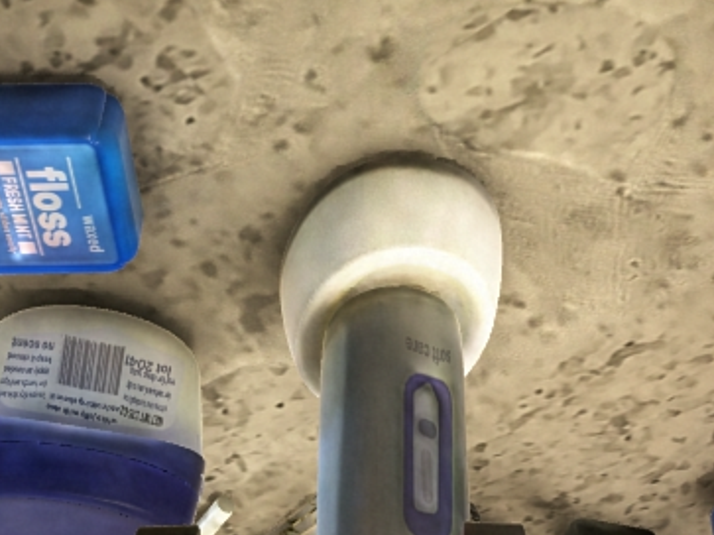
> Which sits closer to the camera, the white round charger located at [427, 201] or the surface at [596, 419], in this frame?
The white round charger located at [427, 201] is nearer.
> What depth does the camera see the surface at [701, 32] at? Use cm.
I'd estimate 24.9 cm.
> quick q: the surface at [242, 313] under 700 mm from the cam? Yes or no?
yes
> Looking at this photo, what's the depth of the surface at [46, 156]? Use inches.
Estimated at 9.8 in.
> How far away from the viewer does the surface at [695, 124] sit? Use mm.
It's about 264 mm away.
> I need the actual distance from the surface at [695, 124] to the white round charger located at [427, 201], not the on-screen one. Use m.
I get 0.057 m.
